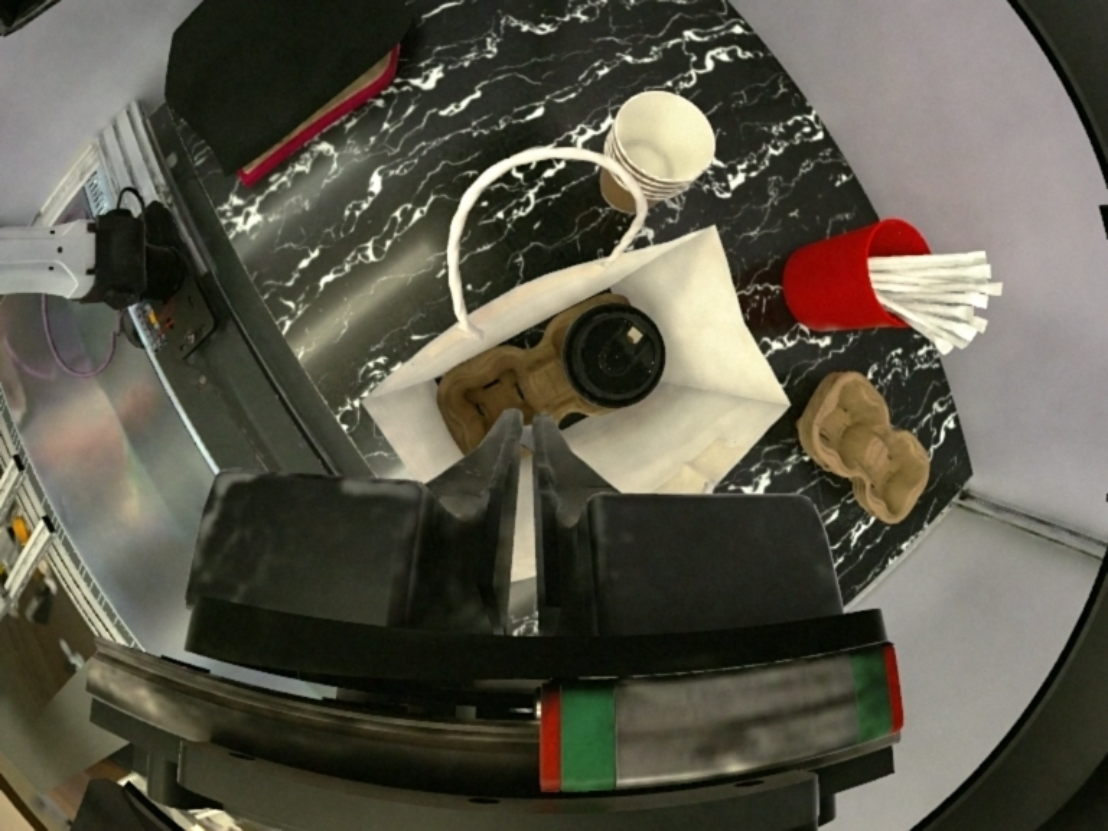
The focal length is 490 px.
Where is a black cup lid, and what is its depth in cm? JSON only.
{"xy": [599, 351], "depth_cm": 39.5}
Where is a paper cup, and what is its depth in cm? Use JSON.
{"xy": [670, 155], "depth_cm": 42.5}
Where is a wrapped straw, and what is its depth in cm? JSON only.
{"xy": [974, 273], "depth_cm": 32.9}
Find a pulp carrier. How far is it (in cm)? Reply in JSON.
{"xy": [859, 400], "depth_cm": 48.6}
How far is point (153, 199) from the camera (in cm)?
43.1
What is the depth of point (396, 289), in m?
0.481
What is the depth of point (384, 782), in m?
0.029
